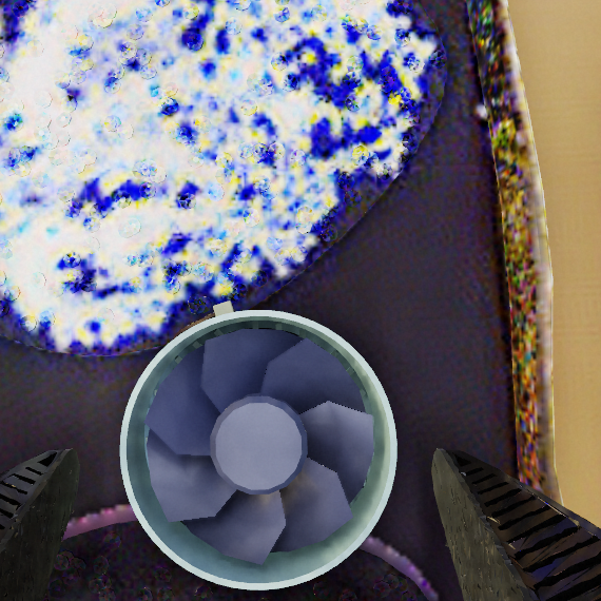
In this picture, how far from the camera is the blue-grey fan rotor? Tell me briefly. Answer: Depth: 5.7 inches.
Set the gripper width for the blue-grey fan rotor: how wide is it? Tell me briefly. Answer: 2.2 inches wide.
